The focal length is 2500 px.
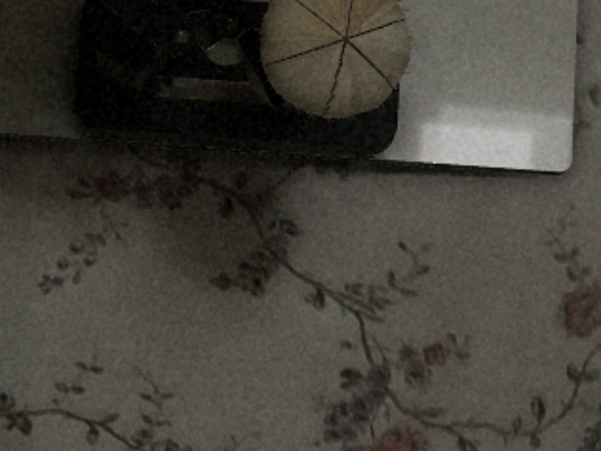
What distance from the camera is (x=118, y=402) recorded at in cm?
105.2

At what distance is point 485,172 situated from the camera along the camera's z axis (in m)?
1.087

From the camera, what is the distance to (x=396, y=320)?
42.33 inches

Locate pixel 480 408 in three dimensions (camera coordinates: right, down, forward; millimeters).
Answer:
(76, 77, 1061)

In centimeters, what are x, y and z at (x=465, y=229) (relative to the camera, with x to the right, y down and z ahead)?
(7.1, 0.2, 108.2)

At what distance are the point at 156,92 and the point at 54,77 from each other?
0.154 ft

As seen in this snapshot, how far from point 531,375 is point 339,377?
0.082 m

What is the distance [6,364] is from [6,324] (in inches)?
0.67

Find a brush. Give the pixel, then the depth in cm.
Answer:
[350,42], 88.0 cm

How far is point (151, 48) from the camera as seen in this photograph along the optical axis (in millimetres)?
1027

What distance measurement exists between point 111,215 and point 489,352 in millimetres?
172

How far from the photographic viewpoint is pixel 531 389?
3.501 feet

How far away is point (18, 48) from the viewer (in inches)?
42.27

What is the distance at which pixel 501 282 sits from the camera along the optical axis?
1076 millimetres

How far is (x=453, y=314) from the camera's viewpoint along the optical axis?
1.074 m
